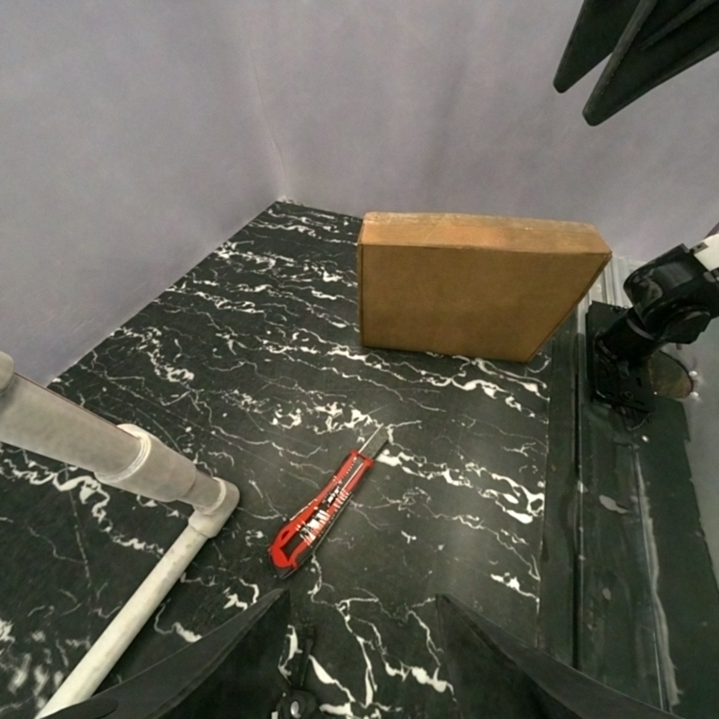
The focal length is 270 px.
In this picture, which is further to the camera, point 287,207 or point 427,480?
point 287,207

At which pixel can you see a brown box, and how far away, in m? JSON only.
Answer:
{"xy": [403, 262], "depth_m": 0.313}

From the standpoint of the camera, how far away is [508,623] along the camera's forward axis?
25.5 cm

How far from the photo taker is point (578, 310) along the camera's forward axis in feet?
1.591

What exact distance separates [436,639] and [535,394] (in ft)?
1.016

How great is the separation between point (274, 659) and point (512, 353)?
0.426m

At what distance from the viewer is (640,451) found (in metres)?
0.339

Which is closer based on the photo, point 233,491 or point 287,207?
point 233,491

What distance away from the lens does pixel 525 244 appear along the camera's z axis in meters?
0.289

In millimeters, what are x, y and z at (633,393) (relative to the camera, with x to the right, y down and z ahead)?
(373, 46, 369)

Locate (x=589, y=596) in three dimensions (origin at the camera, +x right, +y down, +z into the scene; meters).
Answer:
(0.226, 0.233, 0.266)

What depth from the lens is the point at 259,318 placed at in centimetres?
49.1

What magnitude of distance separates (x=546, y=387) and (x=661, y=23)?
1.158ft

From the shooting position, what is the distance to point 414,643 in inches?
9.80

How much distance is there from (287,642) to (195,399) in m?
0.306

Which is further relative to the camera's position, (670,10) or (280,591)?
(670,10)

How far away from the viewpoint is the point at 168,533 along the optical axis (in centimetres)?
30.3

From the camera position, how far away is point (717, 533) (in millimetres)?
290
